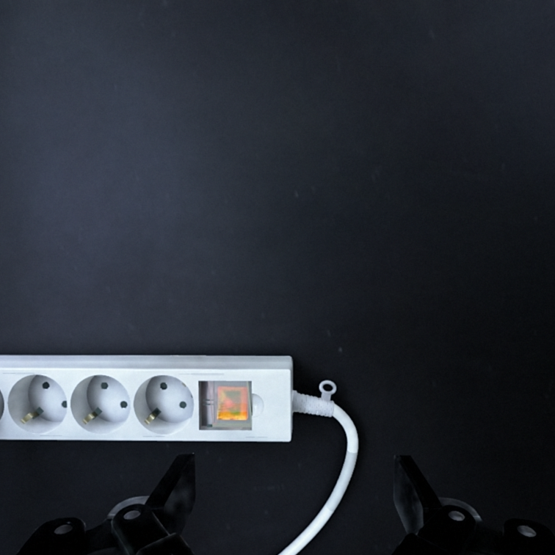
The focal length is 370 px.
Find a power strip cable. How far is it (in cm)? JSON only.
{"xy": [341, 487], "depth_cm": 27.3}
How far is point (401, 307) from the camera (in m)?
0.278
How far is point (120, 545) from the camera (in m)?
0.107
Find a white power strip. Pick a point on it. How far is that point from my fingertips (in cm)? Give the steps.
Where the fingertips would meet: pixel (295, 459), depth ≈ 17.5 cm
White power strip: pixel (108, 398), depth ≈ 26.2 cm
Ahead = object depth - fingertip depth = 26.2 - 17.5 = 8.7 cm
Right of the fingertips ≈ -13.2 cm
Down from the fingertips ≈ -0.1 cm
Distance = √(ahead² + right² + down²) = √(8.7² + (-13.2)² + (-0.1)²) = 15.8 cm
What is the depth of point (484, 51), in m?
0.269
